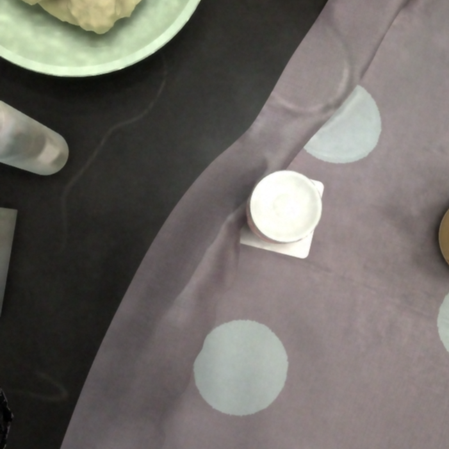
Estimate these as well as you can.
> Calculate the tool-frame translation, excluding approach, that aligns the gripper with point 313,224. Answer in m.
0.049 m to the right, then 0.052 m down.
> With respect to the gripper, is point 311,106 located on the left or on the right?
Right.
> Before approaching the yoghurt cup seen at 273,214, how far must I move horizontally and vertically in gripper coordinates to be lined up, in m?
0.023 m to the right, then 0.046 m down.
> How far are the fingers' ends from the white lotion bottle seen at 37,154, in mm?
272 mm.
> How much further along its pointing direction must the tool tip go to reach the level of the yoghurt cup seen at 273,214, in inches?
8.0 in.
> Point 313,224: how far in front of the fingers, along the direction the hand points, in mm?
198 mm.
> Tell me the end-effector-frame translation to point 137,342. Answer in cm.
7.5 cm to the left, then 15.0 cm down, then 20.4 cm forward.
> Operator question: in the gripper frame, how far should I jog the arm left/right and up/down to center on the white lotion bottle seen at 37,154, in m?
0.137 m to the left, then 0.015 m down.
